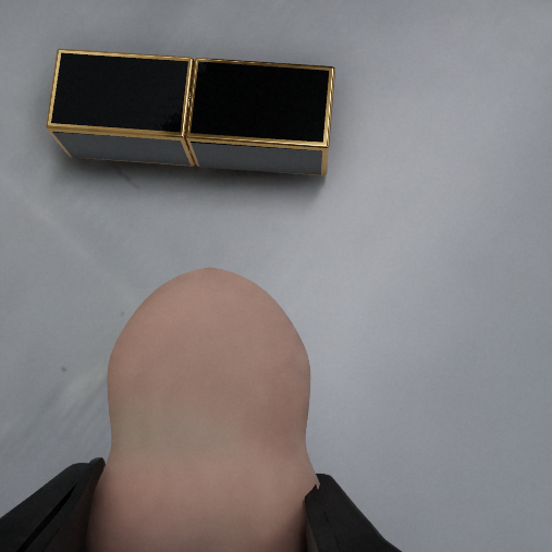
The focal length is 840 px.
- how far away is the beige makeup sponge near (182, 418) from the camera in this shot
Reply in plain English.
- I'd say 4.9in.
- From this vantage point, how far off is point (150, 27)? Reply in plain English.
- That's 9.7in.
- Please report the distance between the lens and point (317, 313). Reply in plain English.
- Maybe 9.0in.
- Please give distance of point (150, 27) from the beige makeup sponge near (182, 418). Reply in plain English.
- My estimate is 6.2in.
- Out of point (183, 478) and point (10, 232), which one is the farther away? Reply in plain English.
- Point (10, 232) lies farther out.
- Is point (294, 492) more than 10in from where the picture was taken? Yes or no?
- no
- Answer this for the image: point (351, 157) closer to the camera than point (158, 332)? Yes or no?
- no
